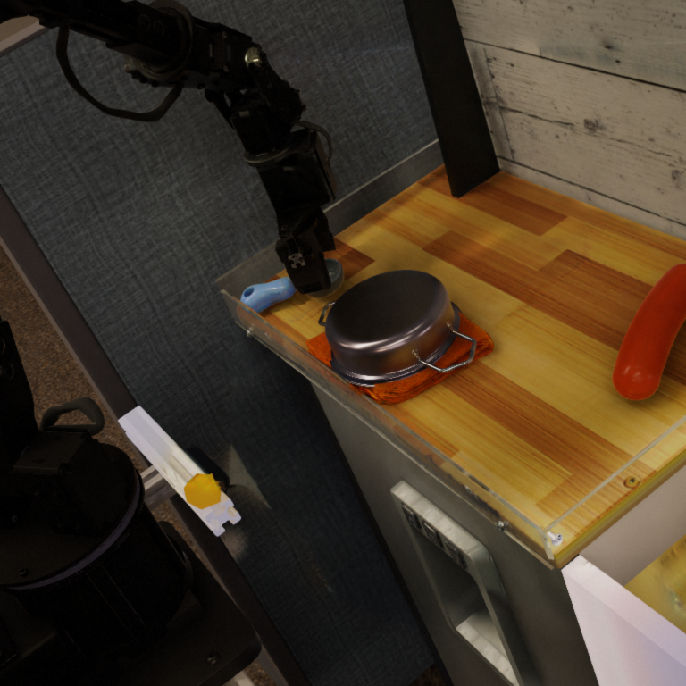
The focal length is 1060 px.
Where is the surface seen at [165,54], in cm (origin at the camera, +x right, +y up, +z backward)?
(-10.7, 17.4, -64.2)

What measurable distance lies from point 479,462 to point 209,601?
0.580ft

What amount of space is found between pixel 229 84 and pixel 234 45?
0.025m

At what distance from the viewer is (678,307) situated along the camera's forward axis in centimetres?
64.7

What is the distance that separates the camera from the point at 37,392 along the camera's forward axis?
1.884m

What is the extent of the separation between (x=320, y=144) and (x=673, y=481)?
0.344 meters

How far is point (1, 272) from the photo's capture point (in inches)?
90.96

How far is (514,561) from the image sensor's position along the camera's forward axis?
0.682 m

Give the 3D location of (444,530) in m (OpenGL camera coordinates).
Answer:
(0.070, -0.130, -0.740)

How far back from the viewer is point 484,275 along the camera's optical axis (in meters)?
0.779

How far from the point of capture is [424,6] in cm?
79.1

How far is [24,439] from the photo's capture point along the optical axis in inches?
21.43

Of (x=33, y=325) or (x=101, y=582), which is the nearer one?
(x=101, y=582)

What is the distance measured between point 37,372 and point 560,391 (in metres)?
1.454

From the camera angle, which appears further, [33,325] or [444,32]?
[33,325]

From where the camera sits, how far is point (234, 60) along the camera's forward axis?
0.697 m
